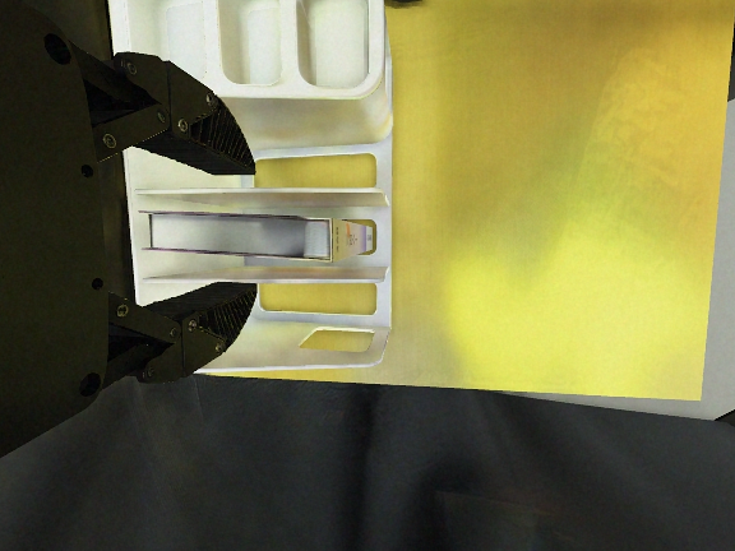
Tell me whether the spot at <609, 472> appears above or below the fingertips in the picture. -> Below.
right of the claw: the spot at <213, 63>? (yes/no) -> No.
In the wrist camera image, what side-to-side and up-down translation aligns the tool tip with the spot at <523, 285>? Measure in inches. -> 10.1 right / 2.7 down
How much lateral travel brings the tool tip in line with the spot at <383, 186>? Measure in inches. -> 3.0 right
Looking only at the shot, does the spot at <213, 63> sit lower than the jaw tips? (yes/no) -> No.
